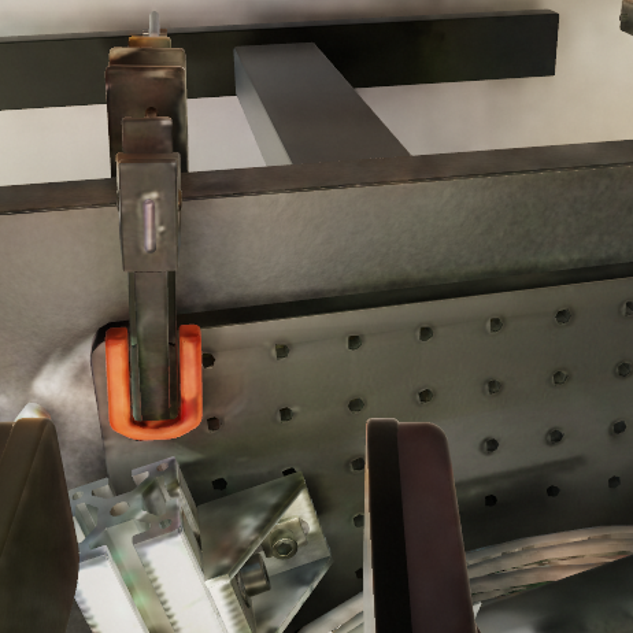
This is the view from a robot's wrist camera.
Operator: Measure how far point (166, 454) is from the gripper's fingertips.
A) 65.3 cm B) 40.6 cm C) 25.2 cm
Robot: C) 25.2 cm
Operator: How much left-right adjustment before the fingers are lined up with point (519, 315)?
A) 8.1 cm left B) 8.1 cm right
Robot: B) 8.1 cm right
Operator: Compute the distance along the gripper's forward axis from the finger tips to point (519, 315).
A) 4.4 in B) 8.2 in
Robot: B) 8.2 in
